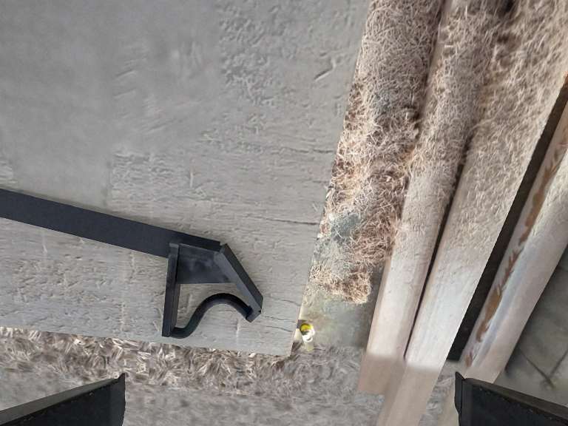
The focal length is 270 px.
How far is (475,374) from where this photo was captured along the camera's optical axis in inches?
46.75

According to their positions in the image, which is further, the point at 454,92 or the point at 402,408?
the point at 402,408

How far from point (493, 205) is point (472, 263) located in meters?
0.216

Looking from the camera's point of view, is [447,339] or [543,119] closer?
[543,119]

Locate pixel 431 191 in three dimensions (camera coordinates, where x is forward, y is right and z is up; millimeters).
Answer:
(908, 503, 74)

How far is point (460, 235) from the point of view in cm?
89.8

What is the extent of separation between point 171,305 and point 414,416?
4.889 ft

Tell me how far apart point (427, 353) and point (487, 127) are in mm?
885

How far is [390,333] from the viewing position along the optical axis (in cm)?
114.6

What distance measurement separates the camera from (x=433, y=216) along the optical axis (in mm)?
942

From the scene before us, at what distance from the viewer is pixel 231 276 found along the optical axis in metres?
0.230

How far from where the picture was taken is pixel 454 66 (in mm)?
770

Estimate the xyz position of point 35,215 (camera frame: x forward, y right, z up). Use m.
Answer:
(0.227, -0.213, -0.002)

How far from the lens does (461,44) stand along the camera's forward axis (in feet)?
2.458

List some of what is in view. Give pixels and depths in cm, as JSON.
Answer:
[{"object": "long black bar", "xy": [204, 261], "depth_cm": 22.8}]

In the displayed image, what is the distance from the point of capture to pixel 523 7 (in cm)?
69.7

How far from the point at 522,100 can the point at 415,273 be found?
0.637 meters

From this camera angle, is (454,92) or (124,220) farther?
(454,92)
